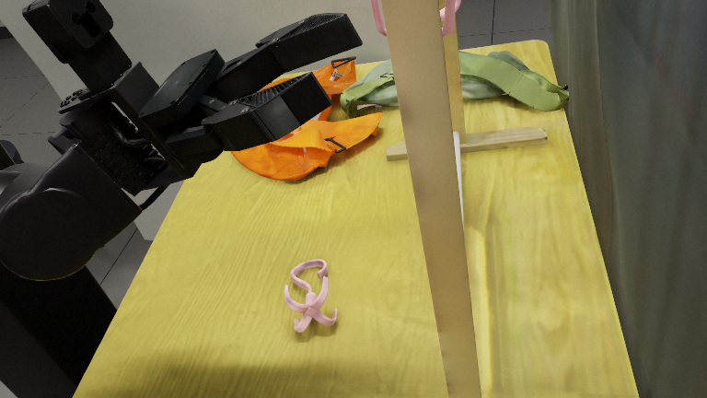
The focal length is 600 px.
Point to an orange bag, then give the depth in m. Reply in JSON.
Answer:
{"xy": [302, 137], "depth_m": 0.916}

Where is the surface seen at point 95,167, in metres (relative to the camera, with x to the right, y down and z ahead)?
(-0.204, -0.025, 0.475)

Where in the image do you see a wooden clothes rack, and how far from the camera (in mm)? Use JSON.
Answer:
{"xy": [424, 55], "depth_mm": 319}

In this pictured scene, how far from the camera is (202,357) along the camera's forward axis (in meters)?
0.69

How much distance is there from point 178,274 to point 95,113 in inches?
13.67

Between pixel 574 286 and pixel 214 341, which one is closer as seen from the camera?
pixel 574 286

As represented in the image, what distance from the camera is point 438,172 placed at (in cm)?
36.9

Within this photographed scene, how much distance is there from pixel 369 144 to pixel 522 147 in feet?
0.77

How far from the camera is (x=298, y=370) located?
2.139 ft

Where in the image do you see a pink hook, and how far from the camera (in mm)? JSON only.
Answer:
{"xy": [311, 300], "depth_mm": 679}

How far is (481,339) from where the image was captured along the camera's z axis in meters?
0.64

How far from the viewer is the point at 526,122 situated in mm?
910

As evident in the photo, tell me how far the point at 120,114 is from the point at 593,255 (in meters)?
0.53

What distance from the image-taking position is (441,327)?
1.534 feet

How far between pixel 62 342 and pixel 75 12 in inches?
26.51

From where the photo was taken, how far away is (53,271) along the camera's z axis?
1.530 ft

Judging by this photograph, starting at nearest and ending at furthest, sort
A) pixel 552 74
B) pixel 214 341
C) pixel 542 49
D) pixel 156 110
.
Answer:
pixel 156 110
pixel 214 341
pixel 552 74
pixel 542 49

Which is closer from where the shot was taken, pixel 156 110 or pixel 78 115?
pixel 156 110

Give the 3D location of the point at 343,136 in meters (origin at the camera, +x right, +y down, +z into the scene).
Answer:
(-0.015, -0.097, 0.940)

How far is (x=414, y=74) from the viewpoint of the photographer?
326 millimetres
